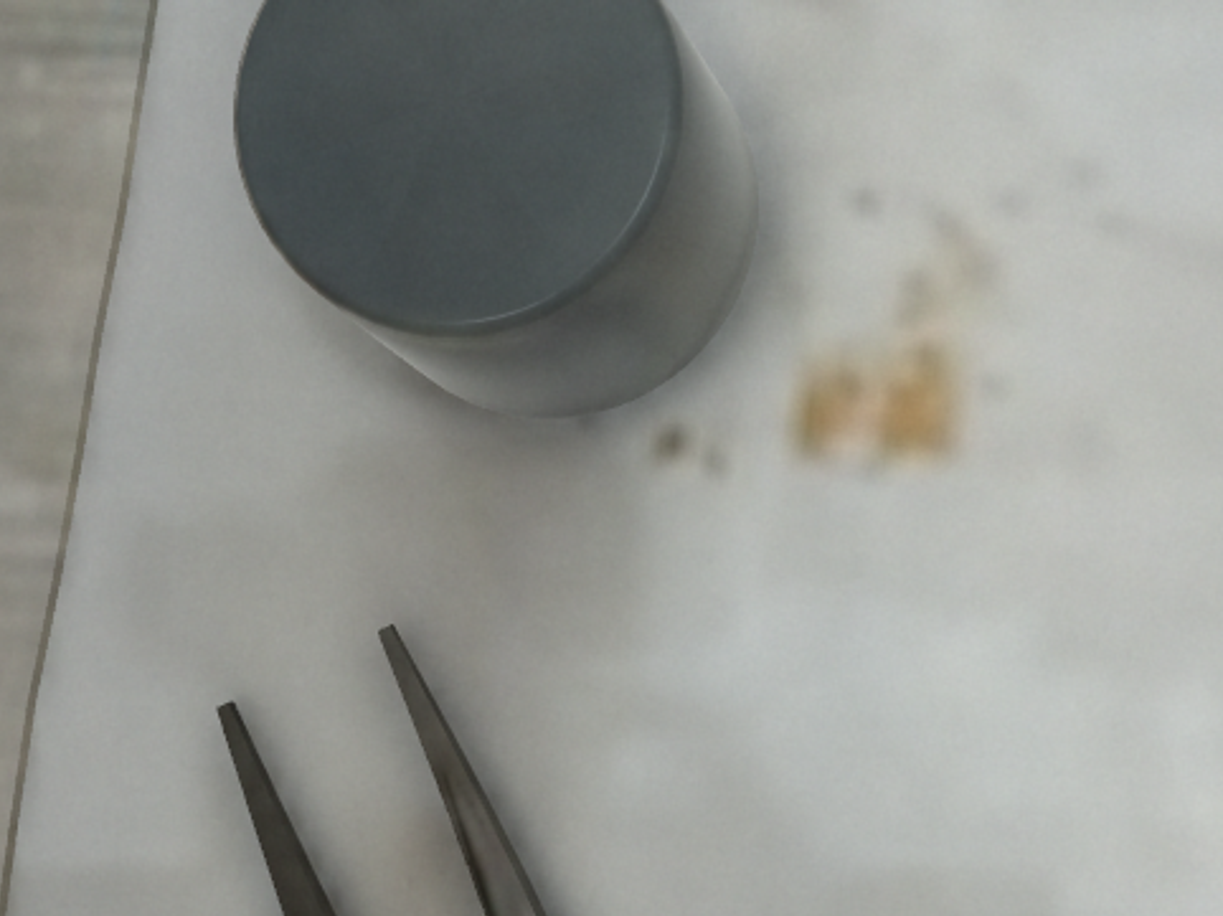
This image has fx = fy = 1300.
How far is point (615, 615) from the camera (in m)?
0.185
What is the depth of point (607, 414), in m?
0.185
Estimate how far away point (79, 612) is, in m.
0.191
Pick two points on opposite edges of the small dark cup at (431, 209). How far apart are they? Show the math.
Physical span ≈ 6.4 cm
Edges: (253, 209), (758, 209)
Span in pixels = 758 - 253 = 505 px
